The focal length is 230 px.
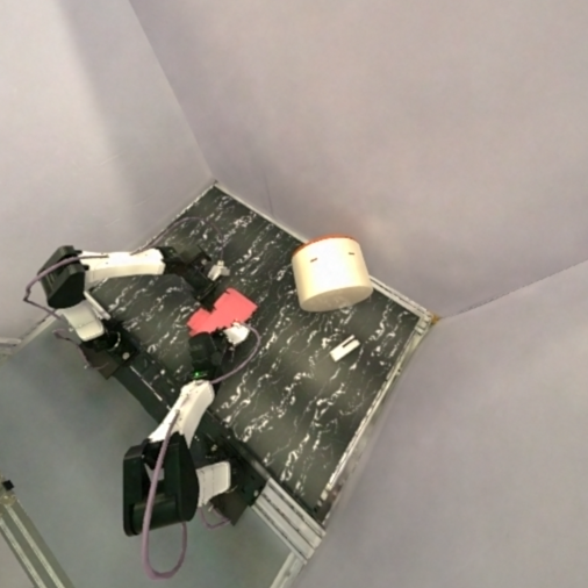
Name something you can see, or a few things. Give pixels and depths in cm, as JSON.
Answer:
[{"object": "white cylinder", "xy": [316, 266], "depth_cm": 68.8}]

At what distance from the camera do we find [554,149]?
311 millimetres

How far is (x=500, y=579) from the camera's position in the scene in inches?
9.90

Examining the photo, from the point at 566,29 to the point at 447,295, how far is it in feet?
2.030

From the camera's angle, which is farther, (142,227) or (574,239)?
(142,227)

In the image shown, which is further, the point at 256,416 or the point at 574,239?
the point at 256,416

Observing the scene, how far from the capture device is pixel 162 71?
727 mm

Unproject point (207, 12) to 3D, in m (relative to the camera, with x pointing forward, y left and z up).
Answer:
(0.457, 0.181, 0.597)

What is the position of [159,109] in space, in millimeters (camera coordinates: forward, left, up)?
(793, 469, 656)

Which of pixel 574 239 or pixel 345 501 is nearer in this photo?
pixel 574 239

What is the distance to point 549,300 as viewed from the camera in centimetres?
40.4

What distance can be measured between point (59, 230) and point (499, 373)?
4.199 feet

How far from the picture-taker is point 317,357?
33.18 inches

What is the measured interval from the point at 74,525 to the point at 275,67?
4.295ft

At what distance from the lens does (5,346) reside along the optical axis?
91.3cm

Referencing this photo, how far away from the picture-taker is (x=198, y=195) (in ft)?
3.728

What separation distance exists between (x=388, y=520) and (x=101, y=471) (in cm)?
83.3

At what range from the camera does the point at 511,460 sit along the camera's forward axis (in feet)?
1.020
